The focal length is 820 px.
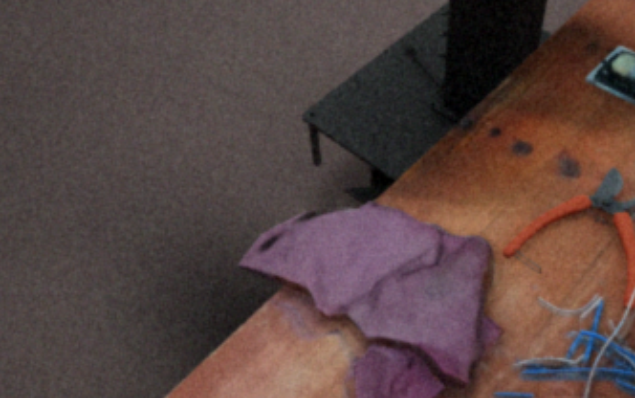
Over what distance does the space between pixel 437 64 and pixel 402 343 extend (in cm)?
114.0

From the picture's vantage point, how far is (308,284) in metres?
0.88

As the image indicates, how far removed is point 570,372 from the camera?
0.81 metres

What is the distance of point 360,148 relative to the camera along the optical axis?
1711 mm

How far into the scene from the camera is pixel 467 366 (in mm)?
798

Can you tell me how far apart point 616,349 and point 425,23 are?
1260 mm

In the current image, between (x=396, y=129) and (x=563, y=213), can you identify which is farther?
(x=396, y=129)

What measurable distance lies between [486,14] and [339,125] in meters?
0.41

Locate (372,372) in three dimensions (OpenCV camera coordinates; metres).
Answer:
(0.055, 0.173, 0.817)

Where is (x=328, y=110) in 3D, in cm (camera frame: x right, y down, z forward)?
(2.5, -19.4, 178.9)

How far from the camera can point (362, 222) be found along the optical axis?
0.89m

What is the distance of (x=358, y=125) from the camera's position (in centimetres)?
175.3

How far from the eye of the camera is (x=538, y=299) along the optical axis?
87.0cm

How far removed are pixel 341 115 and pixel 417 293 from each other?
0.97 metres

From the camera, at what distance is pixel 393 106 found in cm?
178.1

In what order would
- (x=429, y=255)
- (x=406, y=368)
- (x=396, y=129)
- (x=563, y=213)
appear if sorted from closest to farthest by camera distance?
1. (x=406, y=368)
2. (x=429, y=255)
3. (x=563, y=213)
4. (x=396, y=129)

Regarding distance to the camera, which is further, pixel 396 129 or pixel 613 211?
pixel 396 129

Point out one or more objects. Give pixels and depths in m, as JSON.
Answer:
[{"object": "orange-handled cutting pliers", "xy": [630, 249], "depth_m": 0.890}, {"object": "purple cloth", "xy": [387, 266], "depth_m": 0.867}]
